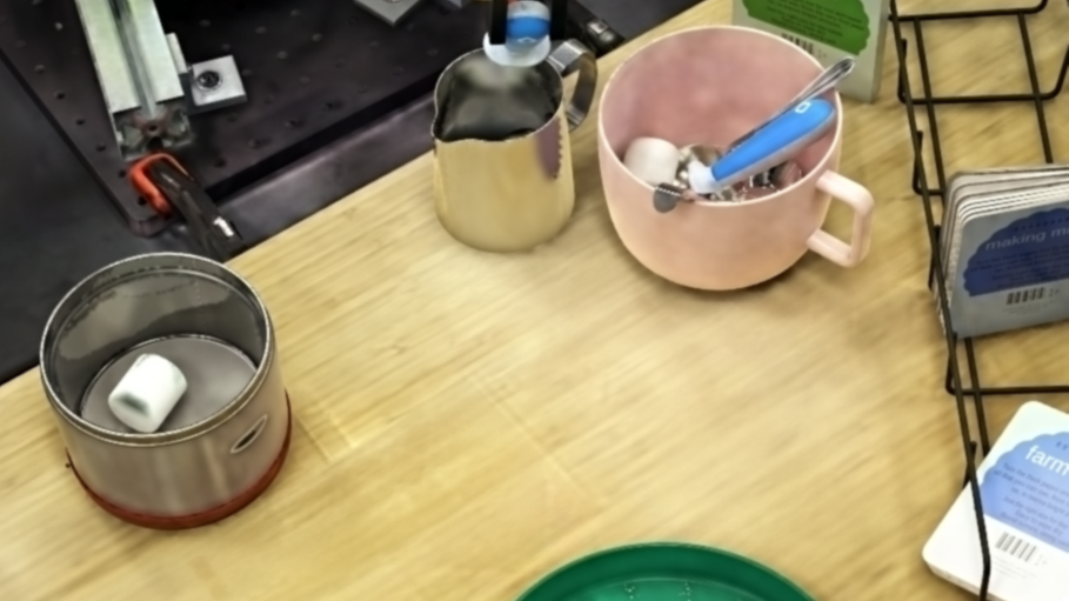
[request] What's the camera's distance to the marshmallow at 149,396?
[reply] 4.0 feet.
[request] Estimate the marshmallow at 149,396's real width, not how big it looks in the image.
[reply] Approximately 0.1 feet.
